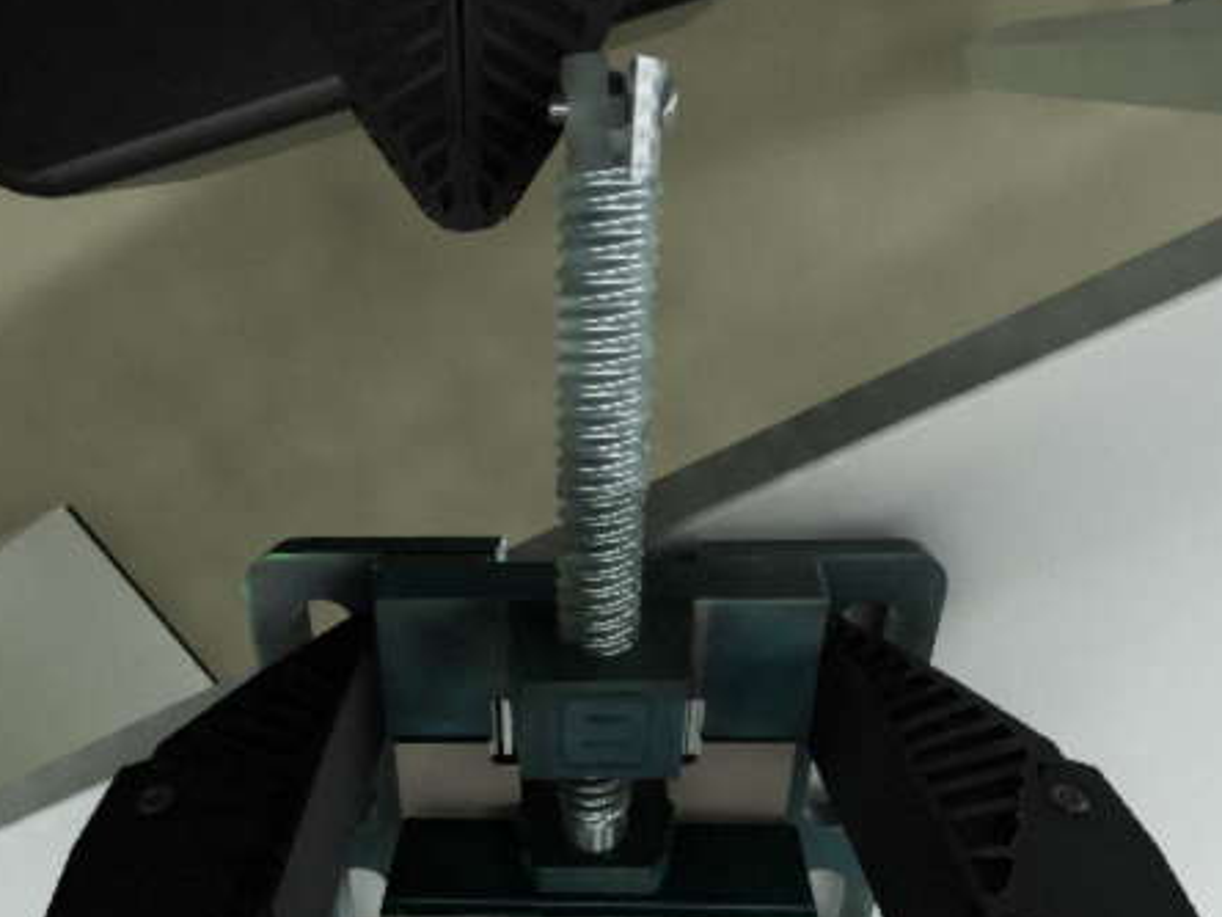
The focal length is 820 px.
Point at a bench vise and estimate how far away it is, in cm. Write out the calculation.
Pixel: (672, 879)
Edges: (249, 567), (814, 697)
Size in the image = sqrt((814 - 249)^2 + (697 - 567)^2) = 580 px
Actual size ≈ 11.0 cm
Distance = focal length * actual size / size in the image = 820 * 11.0 / 580 = 15.6 cm
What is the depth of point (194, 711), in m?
0.20
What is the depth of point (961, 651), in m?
0.18
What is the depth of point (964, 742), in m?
0.13
